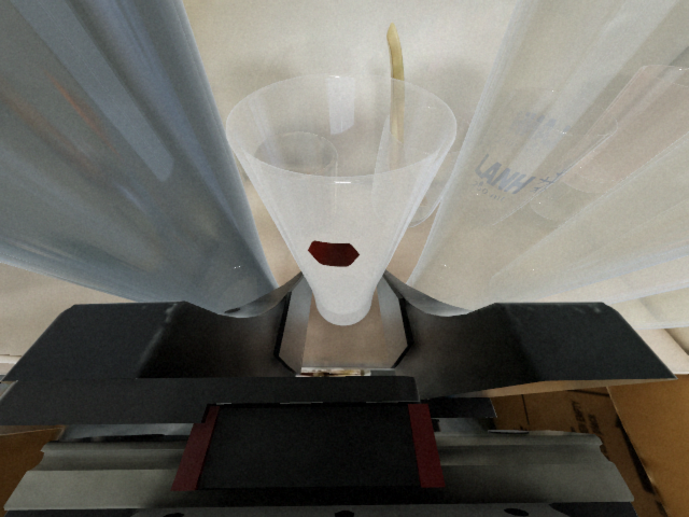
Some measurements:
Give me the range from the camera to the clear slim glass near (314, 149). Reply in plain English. The depth of the clear slim glass near (314, 149) is 8.9 cm.
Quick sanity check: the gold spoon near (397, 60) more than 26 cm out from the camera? no
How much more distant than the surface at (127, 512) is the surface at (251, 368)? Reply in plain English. The surface at (251, 368) is more remote from the camera than the surface at (127, 512) by 3.6 cm.
